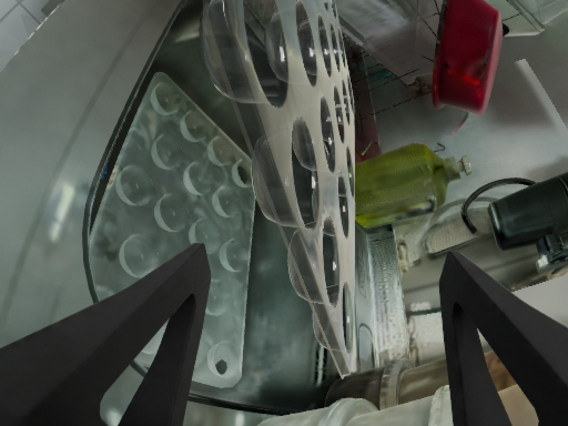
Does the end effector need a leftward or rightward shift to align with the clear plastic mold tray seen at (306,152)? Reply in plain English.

Left, I think.

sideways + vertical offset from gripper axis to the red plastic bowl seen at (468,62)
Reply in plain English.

Shift 6.7 inches to the right and 1.4 inches down.

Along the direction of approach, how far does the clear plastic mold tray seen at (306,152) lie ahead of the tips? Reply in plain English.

Around 3.0 inches to go.

